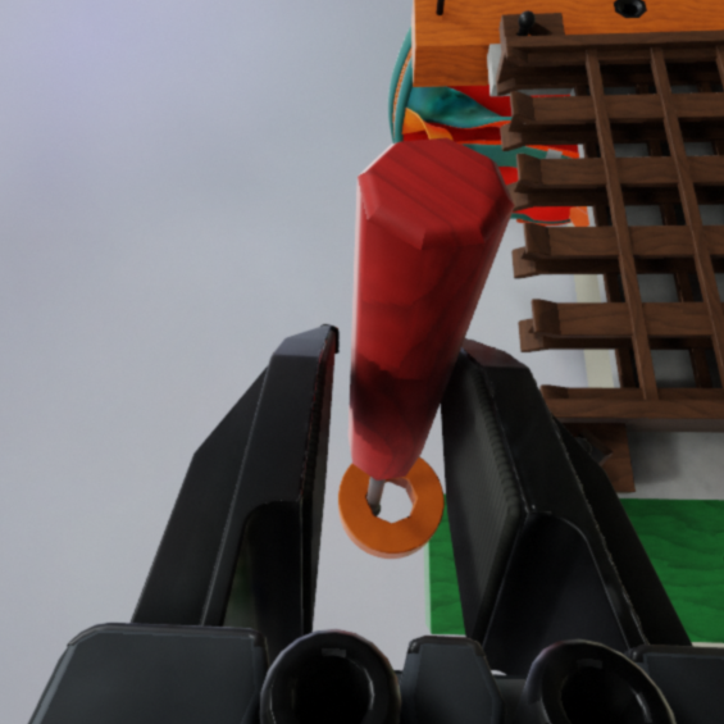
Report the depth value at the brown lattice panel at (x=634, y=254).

about 224mm

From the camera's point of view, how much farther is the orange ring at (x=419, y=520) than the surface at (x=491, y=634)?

about 88mm

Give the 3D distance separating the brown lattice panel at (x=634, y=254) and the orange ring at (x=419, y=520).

about 148mm

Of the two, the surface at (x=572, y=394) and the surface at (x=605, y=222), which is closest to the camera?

the surface at (x=572, y=394)

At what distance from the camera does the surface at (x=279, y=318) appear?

about 765mm

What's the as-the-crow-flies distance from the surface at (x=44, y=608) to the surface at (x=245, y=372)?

about 368mm

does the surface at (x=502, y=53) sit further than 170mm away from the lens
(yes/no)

yes

